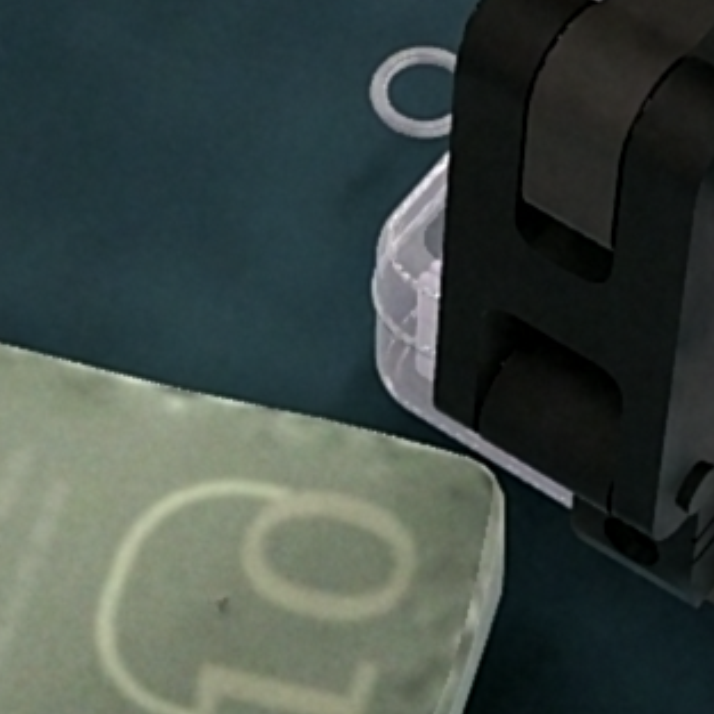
The range from the camera to the spot at pixel (201, 580) is 21 in.
Of the spot at pixel (596, 459) and the spot at pixel (464, 445), nearest the camera position is the spot at pixel (596, 459).
The camera's distance to the spot at pixel (80, 525) comes out to 22 in.
